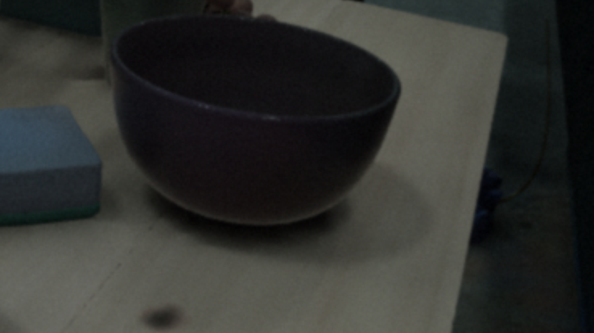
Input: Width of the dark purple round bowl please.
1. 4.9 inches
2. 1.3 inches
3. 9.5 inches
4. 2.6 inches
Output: 1.
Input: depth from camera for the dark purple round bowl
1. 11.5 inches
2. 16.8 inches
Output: 2.
